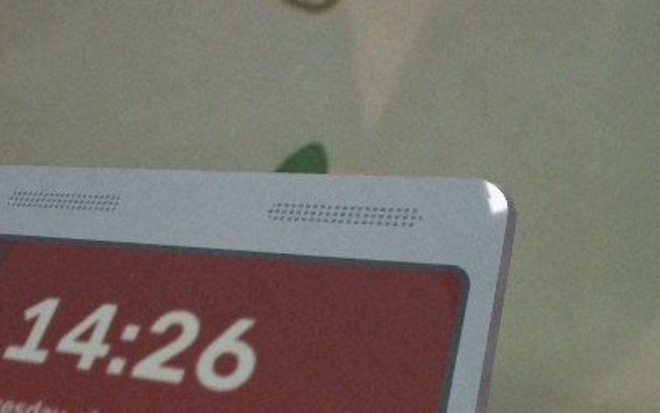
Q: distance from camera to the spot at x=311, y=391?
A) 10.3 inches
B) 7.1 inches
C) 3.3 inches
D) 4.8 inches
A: D
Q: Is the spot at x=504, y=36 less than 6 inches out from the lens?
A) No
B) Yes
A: A
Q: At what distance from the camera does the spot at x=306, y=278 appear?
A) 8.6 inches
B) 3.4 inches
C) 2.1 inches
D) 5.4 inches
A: D
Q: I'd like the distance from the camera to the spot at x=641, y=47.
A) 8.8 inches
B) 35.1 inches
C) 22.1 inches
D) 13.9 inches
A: D
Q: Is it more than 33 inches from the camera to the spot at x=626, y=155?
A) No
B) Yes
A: A
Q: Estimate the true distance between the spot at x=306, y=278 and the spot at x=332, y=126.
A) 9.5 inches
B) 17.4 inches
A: A
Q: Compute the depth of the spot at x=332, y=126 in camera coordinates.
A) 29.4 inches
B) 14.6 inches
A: B
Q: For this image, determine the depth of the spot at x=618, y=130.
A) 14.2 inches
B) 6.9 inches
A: A
